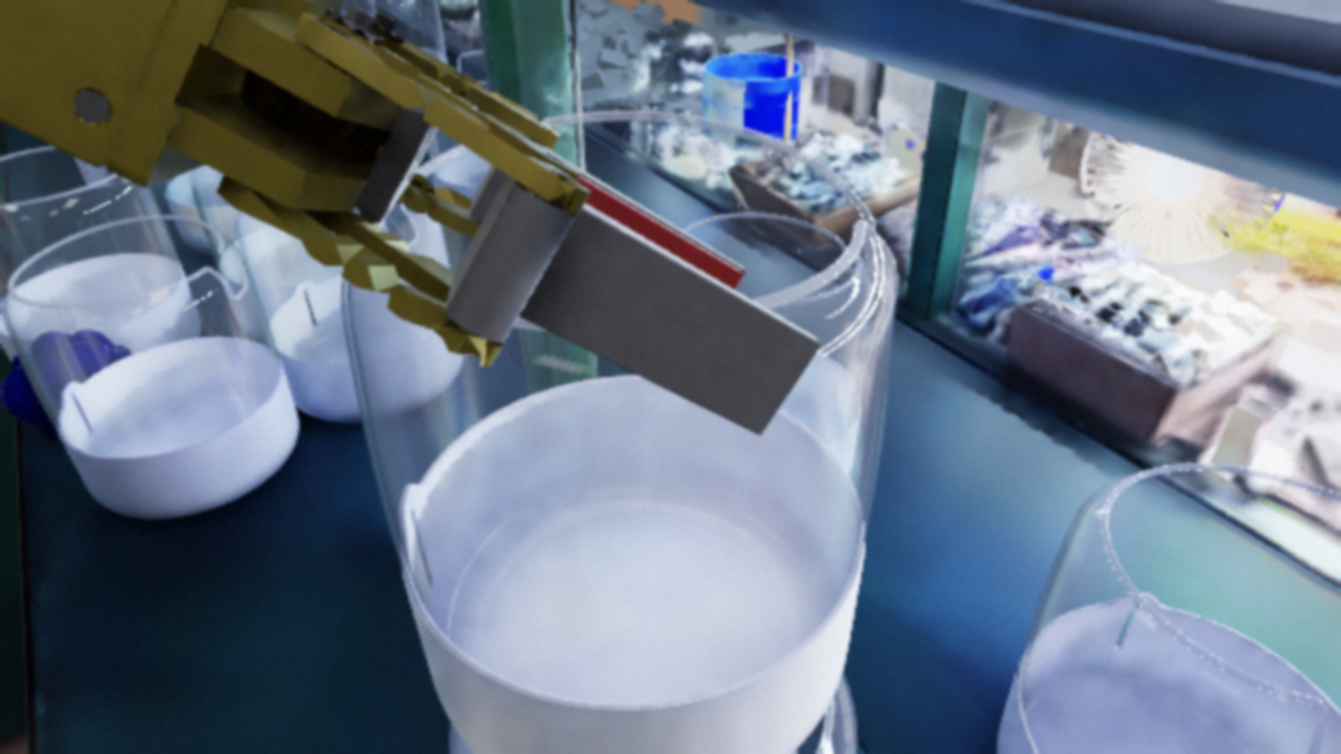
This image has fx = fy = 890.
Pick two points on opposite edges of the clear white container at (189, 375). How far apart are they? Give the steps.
True size ≈ 25.5 cm
Opposite edges: (98, 226), (211, 508)
Apparent size = sqrt((211 - 98)^2 + (508 - 226)^2) = 304 px
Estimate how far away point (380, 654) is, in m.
0.62
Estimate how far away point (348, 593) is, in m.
0.66
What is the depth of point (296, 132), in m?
0.15
